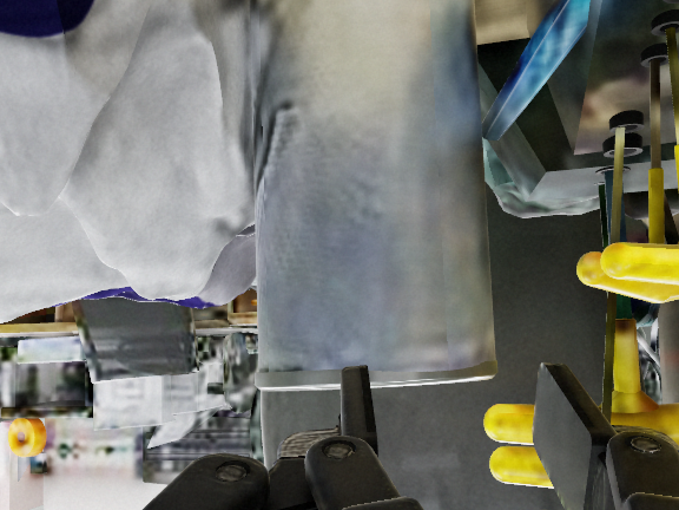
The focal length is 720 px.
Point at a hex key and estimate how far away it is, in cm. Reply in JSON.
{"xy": [657, 266], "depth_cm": 21.9}
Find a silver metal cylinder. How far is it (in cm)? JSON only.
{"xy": [368, 294], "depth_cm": 24.3}
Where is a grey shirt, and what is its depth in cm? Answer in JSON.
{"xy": [61, 57], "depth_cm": 20.8}
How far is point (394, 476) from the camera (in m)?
0.536
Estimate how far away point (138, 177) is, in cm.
26.3
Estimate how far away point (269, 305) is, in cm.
26.1
